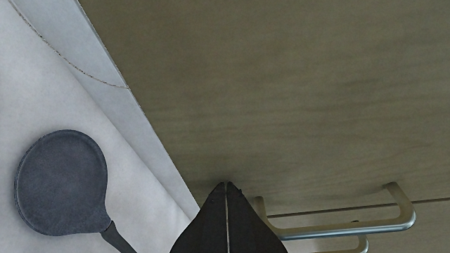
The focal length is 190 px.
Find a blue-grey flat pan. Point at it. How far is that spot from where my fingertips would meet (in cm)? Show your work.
Where the fingertips would meet: pixel (226, 185), depth ≈ 13.5 cm
Blue-grey flat pan: pixel (54, 171), depth ≈ 37.3 cm
Forward = object depth - fingertip depth = 37.3 - 13.5 = 23.8 cm
Right of the fingertips ≈ -33.0 cm
Down from the fingertips ≈ 4.7 cm
Straight-line distance = √(forward² + right² + down²) = √(23.8² + (-33.0)² + 4.7²) = 41.0 cm
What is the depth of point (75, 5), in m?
0.356
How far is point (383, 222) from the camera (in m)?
0.127
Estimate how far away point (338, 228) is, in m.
0.129
